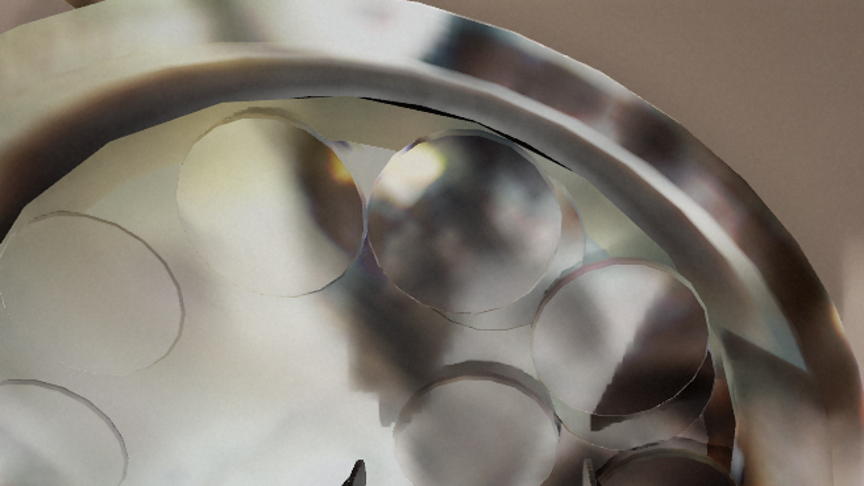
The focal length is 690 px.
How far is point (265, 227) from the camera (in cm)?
8.9
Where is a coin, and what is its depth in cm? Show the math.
Position in the image: (472, 431)
Endpoints: (392, 440), (558, 440)
Apparent size = 558 - 392 = 166 px
Actual size ≈ 2.4 cm
Distance from the camera = focal length · actual size / apparent size = 690 · 2.4 / 166 = 10.0 cm
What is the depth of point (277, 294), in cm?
9.3
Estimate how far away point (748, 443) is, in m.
0.108
